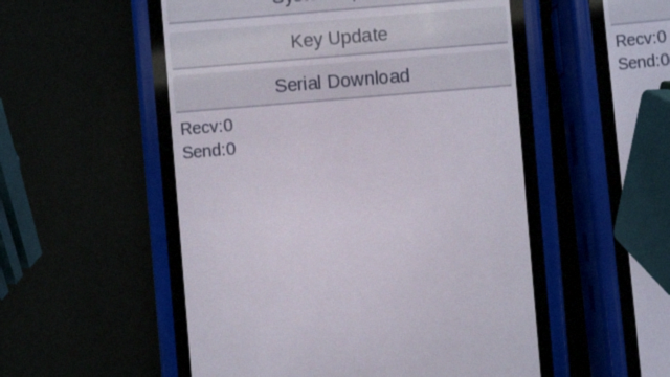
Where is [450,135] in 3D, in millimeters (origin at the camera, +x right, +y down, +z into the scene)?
(23, -10, 113)

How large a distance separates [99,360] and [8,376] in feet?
0.072

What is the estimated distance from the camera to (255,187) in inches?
4.43

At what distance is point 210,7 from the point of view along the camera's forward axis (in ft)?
0.370

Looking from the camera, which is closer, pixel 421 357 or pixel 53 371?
pixel 421 357

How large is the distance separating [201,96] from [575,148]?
0.078 meters

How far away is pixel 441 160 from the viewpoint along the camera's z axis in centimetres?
11.3

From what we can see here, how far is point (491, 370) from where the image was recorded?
0.113 meters

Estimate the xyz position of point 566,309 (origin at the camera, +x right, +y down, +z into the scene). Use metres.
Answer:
(0.057, 0.030, 0.140)

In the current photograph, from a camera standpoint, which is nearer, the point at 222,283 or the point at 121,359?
the point at 222,283

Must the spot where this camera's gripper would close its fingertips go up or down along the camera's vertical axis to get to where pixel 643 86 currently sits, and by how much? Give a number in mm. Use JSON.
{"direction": "up", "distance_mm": 18}

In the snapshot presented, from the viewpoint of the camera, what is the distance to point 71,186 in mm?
148

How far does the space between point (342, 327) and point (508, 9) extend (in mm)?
70

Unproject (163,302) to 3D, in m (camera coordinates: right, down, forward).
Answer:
(-0.034, 0.022, 0.112)

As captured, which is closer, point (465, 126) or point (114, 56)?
point (465, 126)

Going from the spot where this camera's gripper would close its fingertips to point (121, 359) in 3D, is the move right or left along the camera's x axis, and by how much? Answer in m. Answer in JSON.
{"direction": "left", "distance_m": 0.050}

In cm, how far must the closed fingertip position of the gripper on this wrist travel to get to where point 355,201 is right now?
3.2

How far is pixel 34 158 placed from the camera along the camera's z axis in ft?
0.490

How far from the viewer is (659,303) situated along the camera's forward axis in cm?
11.5

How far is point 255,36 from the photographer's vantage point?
11.3cm

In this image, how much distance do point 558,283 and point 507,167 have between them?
0.082ft

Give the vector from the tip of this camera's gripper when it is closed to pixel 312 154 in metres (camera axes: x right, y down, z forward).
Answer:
(-0.003, -0.005, 0.031)

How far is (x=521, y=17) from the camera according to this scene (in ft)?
0.371

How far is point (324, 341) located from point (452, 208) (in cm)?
3.6

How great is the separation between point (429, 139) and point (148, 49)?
0.191ft
